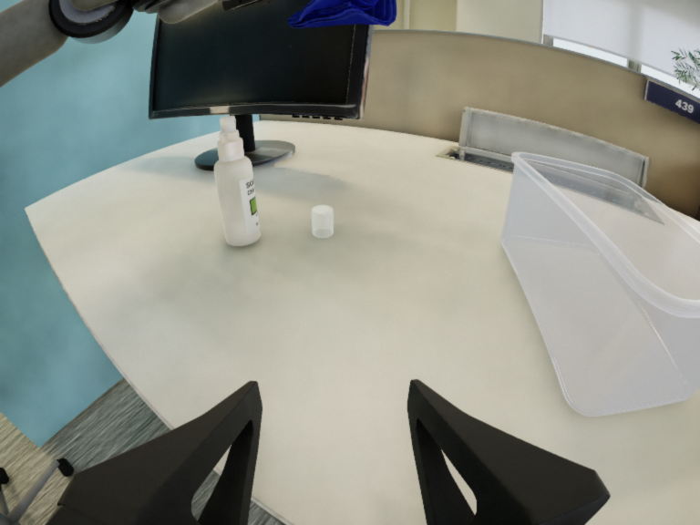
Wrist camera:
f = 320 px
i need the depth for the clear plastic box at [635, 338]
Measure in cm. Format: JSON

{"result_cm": 10.5}

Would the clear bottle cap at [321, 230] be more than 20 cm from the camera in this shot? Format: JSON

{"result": true}

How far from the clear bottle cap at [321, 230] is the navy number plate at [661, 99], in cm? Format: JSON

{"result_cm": 81.1}

